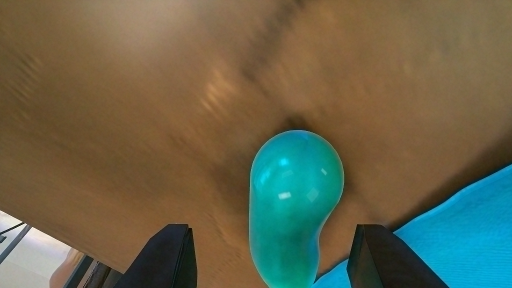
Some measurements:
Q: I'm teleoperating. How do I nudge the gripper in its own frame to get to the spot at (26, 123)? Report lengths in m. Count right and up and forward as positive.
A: (-0.083, 0.039, 0.017)
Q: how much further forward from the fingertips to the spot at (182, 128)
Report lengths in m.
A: 0.010
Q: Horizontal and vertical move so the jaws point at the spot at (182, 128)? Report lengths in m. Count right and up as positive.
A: (-0.029, 0.040)
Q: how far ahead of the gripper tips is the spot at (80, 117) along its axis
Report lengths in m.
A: 0.014
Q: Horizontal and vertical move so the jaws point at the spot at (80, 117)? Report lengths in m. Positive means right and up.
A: (-0.062, 0.042)
